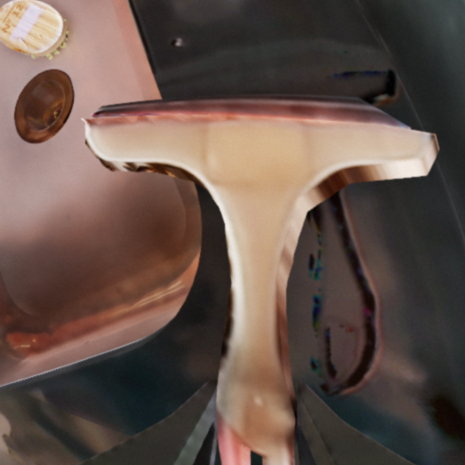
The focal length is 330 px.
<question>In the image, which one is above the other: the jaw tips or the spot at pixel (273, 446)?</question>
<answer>The jaw tips appear above the spot at pixel (273, 446) in the image.</answer>
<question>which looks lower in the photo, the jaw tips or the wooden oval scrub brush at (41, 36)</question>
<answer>In the photo, the jaw tips appear lower than the wooden oval scrub brush at (41, 36).</answer>
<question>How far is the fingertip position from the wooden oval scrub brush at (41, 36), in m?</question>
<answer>I estimate 0.384 metres.</answer>
